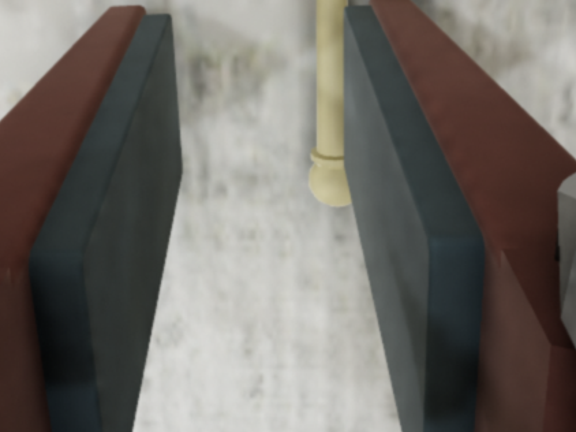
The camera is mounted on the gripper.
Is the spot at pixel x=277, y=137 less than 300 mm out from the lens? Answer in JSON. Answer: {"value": true}
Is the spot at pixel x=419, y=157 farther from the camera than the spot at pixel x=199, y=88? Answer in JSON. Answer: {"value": false}
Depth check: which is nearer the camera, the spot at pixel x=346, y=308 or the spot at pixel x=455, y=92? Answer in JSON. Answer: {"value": "spot at pixel x=455, y=92"}
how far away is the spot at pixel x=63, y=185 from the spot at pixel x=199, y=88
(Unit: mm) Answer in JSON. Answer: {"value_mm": 60}
